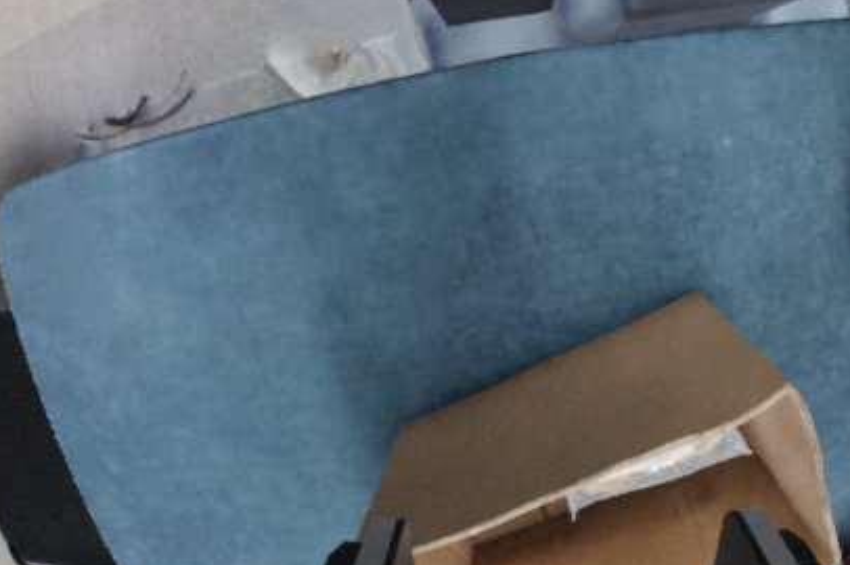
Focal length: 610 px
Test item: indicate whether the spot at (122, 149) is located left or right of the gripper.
left
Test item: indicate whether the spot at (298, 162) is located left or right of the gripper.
left
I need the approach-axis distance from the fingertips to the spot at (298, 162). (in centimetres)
around 29.2 cm
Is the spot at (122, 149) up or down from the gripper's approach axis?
up
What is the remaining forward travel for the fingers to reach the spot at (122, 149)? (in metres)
around 0.292 m
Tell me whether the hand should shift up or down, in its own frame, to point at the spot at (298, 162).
up
